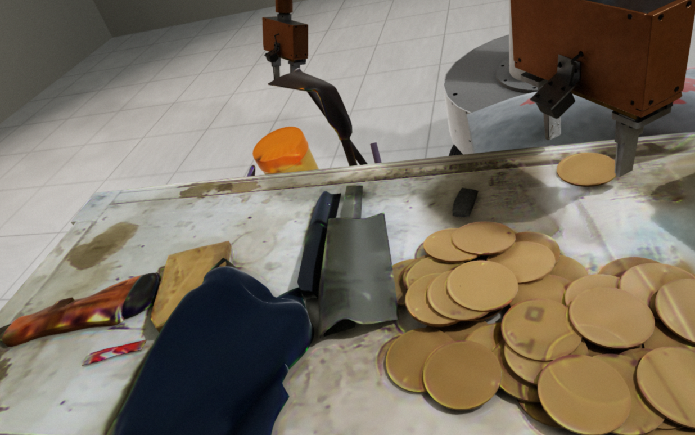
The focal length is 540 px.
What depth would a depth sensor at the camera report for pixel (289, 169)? 1100 millimetres.
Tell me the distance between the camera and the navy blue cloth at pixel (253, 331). 450 millimetres.
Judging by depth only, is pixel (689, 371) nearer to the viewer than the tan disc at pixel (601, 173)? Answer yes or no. Yes.
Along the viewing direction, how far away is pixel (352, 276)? 484 millimetres.
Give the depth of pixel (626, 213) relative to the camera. 490 millimetres.
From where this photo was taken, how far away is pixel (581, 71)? 467 millimetres.
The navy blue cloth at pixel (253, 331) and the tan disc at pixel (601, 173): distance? 370 millimetres.
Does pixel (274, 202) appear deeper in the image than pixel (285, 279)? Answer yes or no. Yes.
